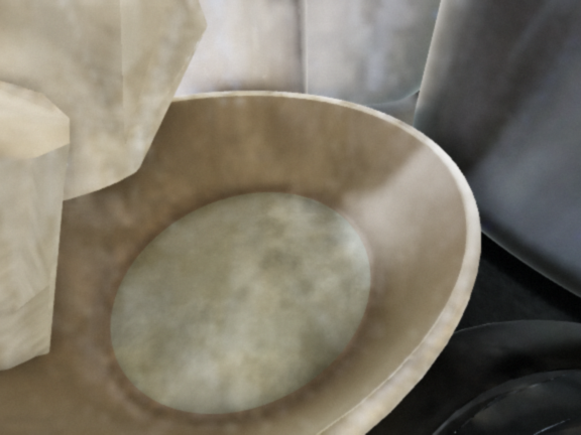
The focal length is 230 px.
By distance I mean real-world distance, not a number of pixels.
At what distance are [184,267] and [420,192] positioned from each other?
8.3cm

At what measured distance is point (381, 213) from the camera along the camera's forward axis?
0.274ft

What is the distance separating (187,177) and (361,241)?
8.1 cm

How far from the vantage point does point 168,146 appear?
3.98 inches

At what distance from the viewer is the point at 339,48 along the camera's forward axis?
0.531ft

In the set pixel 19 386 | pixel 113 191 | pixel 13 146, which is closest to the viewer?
pixel 13 146

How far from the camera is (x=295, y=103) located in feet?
0.32

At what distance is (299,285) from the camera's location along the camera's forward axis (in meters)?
0.08

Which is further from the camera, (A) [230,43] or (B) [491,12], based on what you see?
(A) [230,43]

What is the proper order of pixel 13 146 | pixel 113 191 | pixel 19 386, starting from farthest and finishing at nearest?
1. pixel 113 191
2. pixel 19 386
3. pixel 13 146

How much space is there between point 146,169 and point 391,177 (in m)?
0.09

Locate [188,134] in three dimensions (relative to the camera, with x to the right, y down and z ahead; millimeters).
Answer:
(-39, -34, 102)

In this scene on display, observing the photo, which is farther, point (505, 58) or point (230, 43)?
point (230, 43)

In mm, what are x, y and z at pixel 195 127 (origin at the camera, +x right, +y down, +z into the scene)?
(-37, -37, 102)

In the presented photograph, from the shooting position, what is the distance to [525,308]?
6.4 centimetres

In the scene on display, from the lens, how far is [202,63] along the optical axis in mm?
98

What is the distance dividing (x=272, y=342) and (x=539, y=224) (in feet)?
0.27

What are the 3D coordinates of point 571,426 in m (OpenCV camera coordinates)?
(0.054, 0.040, 0.036)

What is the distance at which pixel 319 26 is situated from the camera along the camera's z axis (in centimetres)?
15.4

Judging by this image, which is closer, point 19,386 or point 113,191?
point 19,386

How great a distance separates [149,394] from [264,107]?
0.330ft

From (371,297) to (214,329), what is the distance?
49 mm

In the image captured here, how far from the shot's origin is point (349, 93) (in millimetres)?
187
